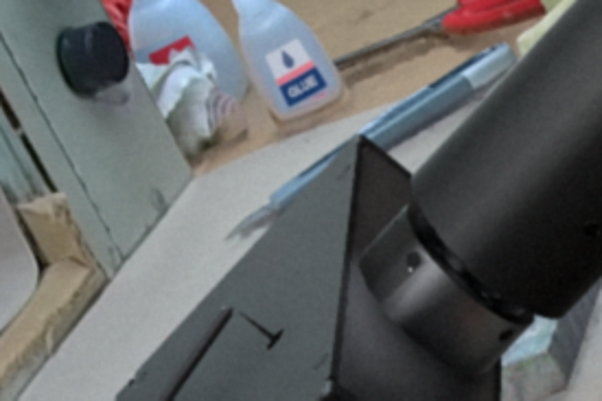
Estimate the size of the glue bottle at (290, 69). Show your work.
Physical size ≈ 5.6 cm
Endpoints: (258, 13), (320, 122)
Size in the image = √((320 - 258)² + (122 - 13)²) = 125 px
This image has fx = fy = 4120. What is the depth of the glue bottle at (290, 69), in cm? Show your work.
Distance = focal length × physical size / size in the image = 4120 × 5.6 / 125 = 184.6 cm
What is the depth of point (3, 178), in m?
1.733
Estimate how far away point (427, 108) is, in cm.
172.3
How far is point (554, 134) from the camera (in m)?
0.838
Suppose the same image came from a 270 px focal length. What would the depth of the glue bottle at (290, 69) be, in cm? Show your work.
Distance = focal length × physical size / size in the image = 270 × 5.6 / 125 = 12.1 cm
